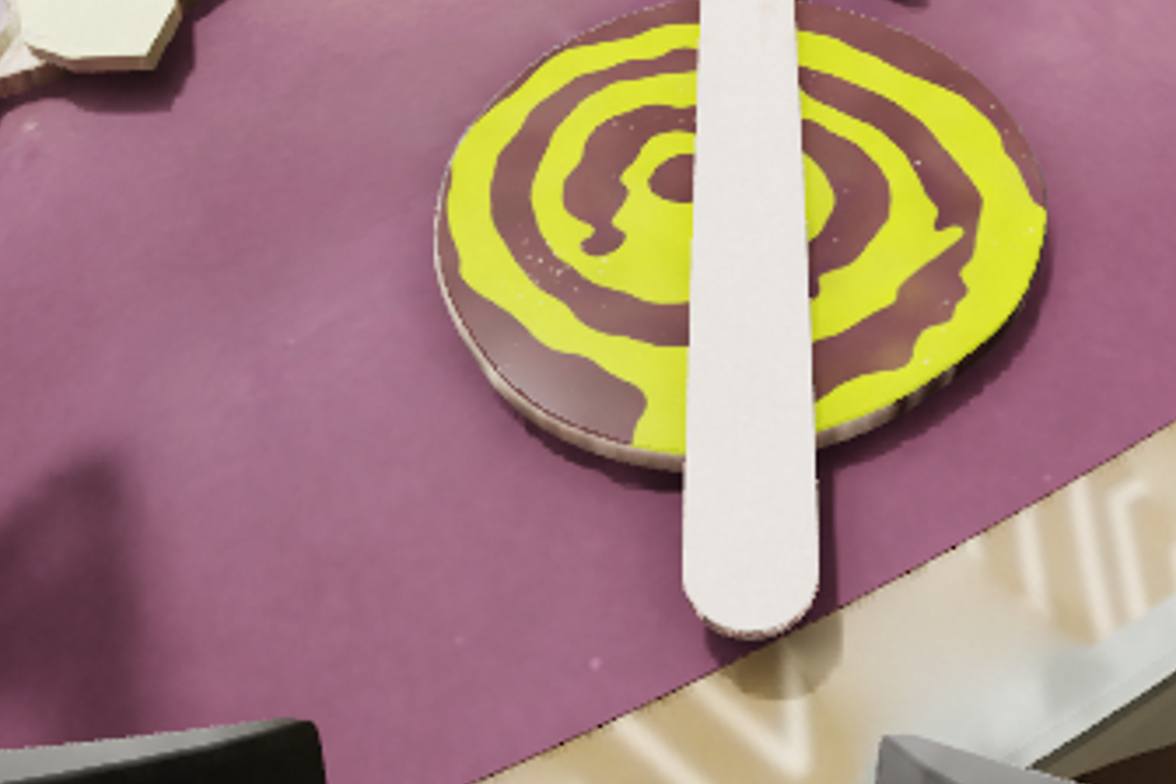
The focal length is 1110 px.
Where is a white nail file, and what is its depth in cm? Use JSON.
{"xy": [729, 474], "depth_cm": 16.4}
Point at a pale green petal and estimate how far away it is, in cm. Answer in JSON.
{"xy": [85, 1], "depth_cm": 23.4}
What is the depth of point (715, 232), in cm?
19.0
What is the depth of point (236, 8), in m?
0.249
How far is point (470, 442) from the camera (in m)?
0.182
